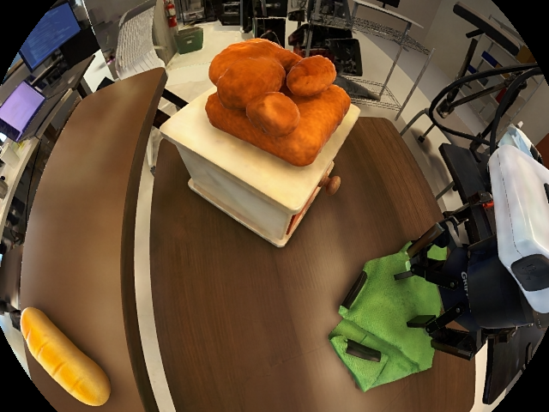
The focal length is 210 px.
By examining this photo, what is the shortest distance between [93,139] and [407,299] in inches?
15.55

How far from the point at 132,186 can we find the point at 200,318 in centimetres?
15.6

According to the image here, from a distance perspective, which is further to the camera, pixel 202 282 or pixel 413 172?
pixel 413 172

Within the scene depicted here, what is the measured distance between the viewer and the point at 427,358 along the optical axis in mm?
163

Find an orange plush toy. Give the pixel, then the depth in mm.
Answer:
(293, 114), 111 mm

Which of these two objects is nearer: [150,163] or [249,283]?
[249,283]

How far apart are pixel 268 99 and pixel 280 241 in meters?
0.157

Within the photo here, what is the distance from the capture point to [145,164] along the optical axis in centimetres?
110.8

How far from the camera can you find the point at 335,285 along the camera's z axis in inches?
8.64

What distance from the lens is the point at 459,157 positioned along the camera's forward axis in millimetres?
332

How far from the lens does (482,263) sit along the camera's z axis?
0.282 ft

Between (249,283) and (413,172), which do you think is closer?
(249,283)

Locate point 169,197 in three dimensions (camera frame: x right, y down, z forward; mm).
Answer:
(-143, -11, 255)

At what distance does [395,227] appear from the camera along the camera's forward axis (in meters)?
0.255

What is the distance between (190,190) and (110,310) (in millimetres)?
197

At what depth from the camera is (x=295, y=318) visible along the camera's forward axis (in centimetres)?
20.2

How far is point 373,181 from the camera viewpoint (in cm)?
28.7

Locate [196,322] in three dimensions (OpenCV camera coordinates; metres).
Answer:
(-0.087, 0.128, 0.192)
